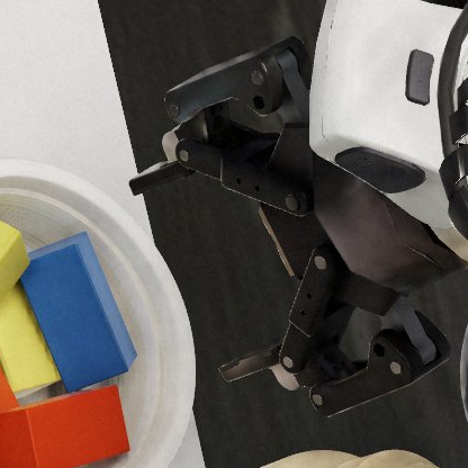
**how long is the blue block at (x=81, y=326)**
0.06 meters.

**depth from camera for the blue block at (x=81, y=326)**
1.45 meters.

